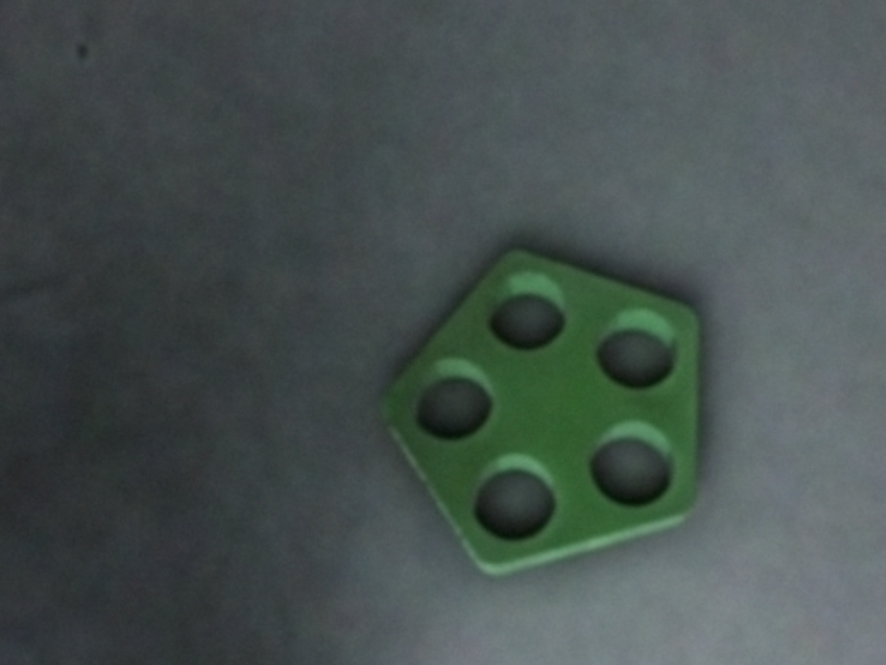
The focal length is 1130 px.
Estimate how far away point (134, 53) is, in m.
0.211
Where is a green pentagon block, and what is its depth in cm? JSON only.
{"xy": [528, 415], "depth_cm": 17.5}
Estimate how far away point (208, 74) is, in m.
0.208
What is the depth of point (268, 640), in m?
0.174
